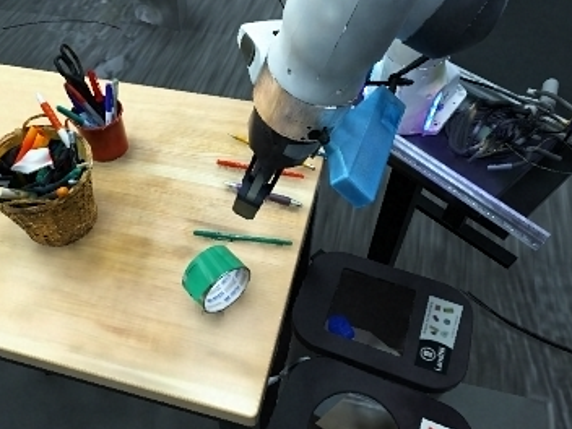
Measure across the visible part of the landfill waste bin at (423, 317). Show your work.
Actual size ≈ 41.4 cm
Edge pixels: (294, 303), (471, 344)
Apparent size = √((471 - 294)² + (344 - 303)²) = 182 px
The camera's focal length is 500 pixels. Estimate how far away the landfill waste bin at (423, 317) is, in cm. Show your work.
Depth = focal length · actual size / apparent size = 500 · 41.4 / 182 = 113.7 cm
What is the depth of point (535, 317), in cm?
178.0
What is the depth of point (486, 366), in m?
1.68
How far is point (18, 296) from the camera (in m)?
0.73
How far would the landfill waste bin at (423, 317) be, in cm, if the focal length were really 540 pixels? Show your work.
Depth = focal length · actual size / apparent size = 540 · 41.4 / 182 = 122.8 cm
